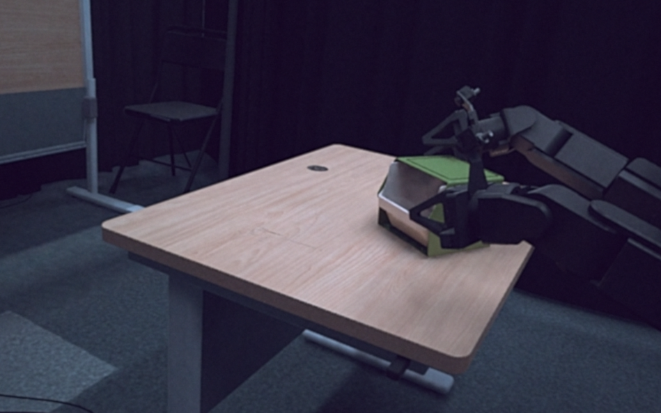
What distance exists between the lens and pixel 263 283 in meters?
0.761

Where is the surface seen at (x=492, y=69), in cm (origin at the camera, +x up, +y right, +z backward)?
(51.8, 61.3, -211.0)

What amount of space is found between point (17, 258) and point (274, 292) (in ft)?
5.494

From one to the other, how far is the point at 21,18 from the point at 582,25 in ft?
6.770

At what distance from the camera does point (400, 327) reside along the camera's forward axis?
68.8 centimetres

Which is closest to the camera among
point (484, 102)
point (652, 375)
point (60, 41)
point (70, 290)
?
point (652, 375)

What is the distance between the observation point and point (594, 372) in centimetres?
171.2

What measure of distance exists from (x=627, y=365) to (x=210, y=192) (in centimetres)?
146.7

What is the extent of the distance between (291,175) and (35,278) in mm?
1187

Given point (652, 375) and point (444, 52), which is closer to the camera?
point (652, 375)

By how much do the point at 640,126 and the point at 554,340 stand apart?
810mm

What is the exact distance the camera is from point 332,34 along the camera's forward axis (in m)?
2.421

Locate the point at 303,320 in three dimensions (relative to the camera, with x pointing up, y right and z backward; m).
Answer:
(-0.155, -0.037, -0.762)

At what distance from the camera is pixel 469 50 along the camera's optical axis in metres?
2.159

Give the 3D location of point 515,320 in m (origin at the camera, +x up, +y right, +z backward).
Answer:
(-0.402, 0.656, -1.972)

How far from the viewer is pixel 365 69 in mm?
2435

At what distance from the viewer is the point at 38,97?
2293mm

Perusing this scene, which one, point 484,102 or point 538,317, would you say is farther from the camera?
point 484,102

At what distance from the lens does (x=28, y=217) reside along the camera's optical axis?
93.86 inches

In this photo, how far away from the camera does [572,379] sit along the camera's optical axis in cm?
167.0

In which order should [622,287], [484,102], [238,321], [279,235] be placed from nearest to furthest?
[622,287]
[279,235]
[238,321]
[484,102]

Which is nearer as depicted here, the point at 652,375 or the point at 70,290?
the point at 652,375

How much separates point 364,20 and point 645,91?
112.1 centimetres
